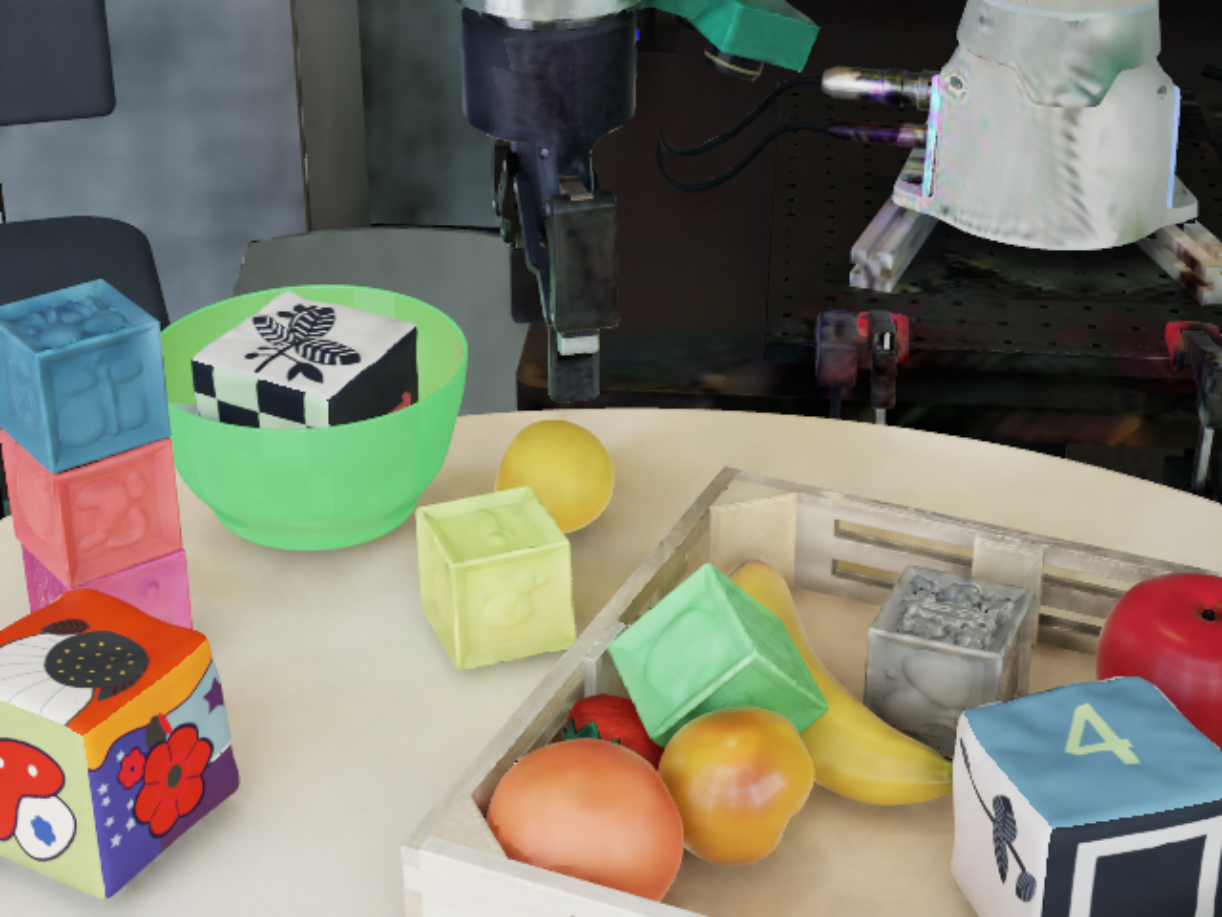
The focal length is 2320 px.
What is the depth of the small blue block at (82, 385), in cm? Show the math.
Actual size ≈ 7.5 cm
Edge pixels: (57, 290), (102, 458)
Apparent size = sqrt((102 - 57)^2 + (458 - 290)^2) = 174 px
Depth = focal length * actual size / apparent size = 2320 * 7.5 / 174 = 100.0 cm
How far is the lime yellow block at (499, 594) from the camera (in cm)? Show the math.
Actual size ≈ 7.4 cm
Edge pixels: (479, 494), (512, 658)
Apparent size = sqrt((512 - 479)^2 + (658 - 494)^2) = 167 px
Depth = focal length * actual size / apparent size = 2320 * 7.4 / 167 = 102.8 cm
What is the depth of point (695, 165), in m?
1.613
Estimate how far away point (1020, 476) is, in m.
1.148
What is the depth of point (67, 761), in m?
0.831
